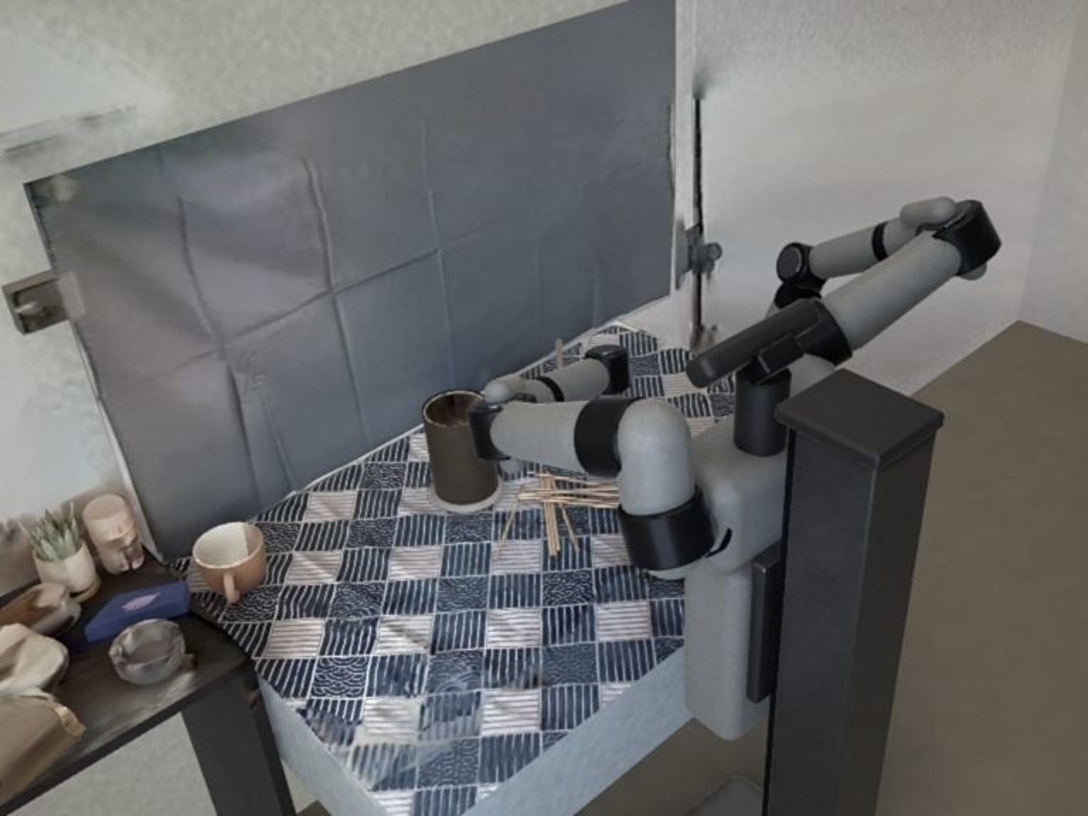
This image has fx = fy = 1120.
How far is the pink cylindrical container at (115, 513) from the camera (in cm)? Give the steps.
Physical span: about 11.7 cm
Opposite edges: (101, 495), (127, 572)
Span in pixels = sqrt((127 - 101)^2 + (572 - 495)^2) = 81 px
Distance = focal length * physical span / span in pixels = 1120 * 11.7 / 81 = 161.8 cm
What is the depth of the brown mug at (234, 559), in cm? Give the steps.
Physical span: about 9.8 cm
Opposite edges: (202, 576), (264, 545)
Span in pixels = sqrt((264 - 202)^2 + (576 - 545)^2) = 69 px
Distance = focal length * physical span / span in pixels = 1120 * 9.8 / 69 = 159.1 cm
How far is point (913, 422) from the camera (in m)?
1.088
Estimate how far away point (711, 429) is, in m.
1.278
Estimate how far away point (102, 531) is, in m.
1.570
